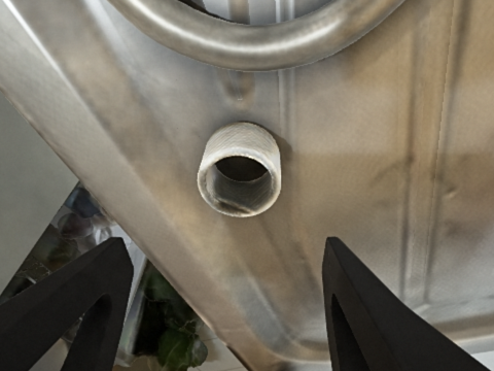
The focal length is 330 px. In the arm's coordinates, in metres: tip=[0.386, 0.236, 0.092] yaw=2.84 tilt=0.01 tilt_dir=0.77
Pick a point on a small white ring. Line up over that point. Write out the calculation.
Small white ring: at (252, 201)
Where the gripper would land: (239, 157)
Offset right in the picture ~ 0.006 m
Offset up in the picture ~ -0.010 m
Picture right, in the arm's axes = (cos(yaw), sin(yaw)) = (cos(2.84), sin(2.84)) = (-0.955, 0.297)
Picture up, in the arm's axes = (-sin(yaw), cos(yaw)) = (-0.297, -0.955)
Move = offset right * picture right + offset up * picture up = 0.006 * (-0.955, 0.297) + (-0.010) * (-0.297, -0.955) = (-0.003, 0.011) m
New position = tip + move = (0.386, 0.236) + (-0.003, 0.011) = (0.383, 0.247) m
Distance to move = sqrt((-0.003)**2 + 0.011**2) = 0.011 m
Lined up before the move (within 0.02 m)? 0.011 < 0.02, so yes
